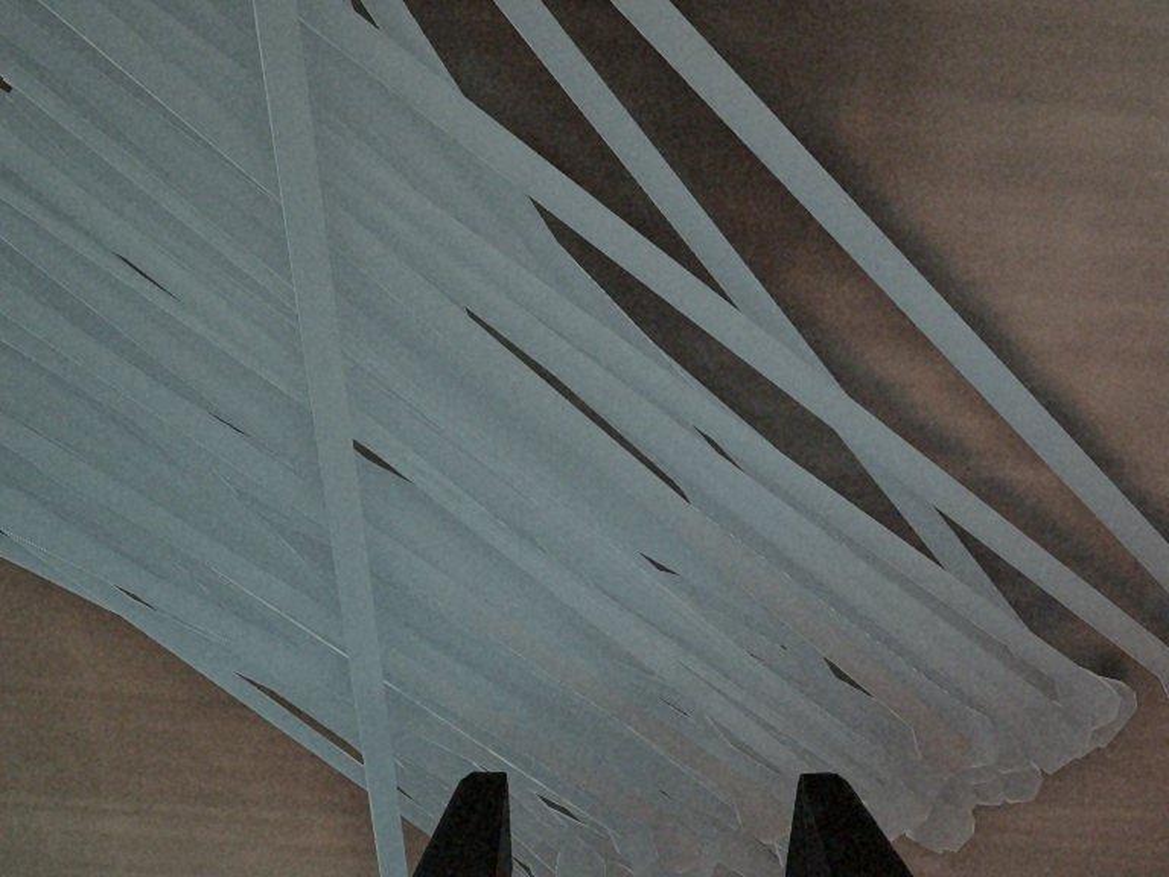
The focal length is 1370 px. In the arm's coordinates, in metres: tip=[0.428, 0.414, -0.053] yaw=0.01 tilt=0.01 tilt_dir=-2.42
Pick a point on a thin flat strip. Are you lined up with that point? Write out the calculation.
Thin flat strip: at (763, 813)
Going straight down, the gripper lands at: (644, 652)
Error right in the picture ~ 0.012 m
Error up in the picture ~ -0.018 m
Picture right, in the arm's axes = (cos(yaw), sin(yaw)) = (cos(0.01), sin(0.01)) = (1.000, 0.010)
Picture up, in the arm's axes = (-sin(yaw), cos(yaw)) = (-0.010, 1.000)
Move = error right * picture right + error up * picture up = 0.012 * (1.000, 0.010) + (-0.018) * (-0.010, 1.000) = (0.012, -0.018) m
Target = tip + move = (0.428, 0.414) + (0.012, -0.018) = (0.440, 0.396) m
Length of the move = sqrt(0.012**2 + (-0.018)**2) = 0.022 m
Lined up (within 0.02 m)? 0.022 >= 0.02, so no
